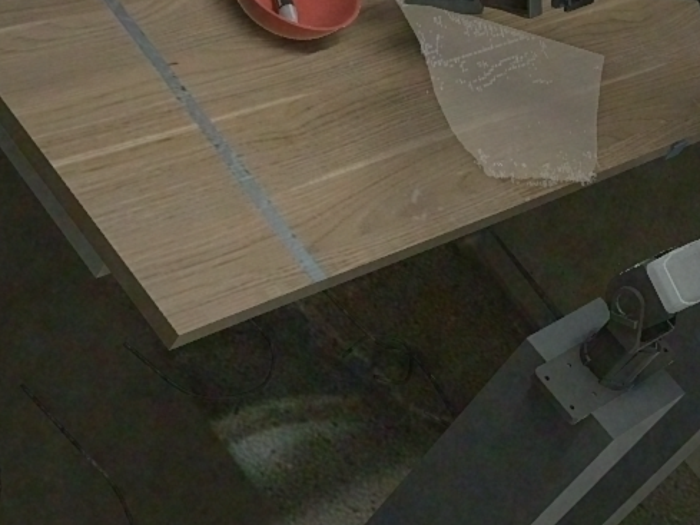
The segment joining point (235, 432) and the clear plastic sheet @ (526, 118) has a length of 0.87 m.
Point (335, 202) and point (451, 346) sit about 1.26 m from each other.
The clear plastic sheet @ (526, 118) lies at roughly 2.32 m from the camera.
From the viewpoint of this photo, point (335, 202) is 2.08 m away.
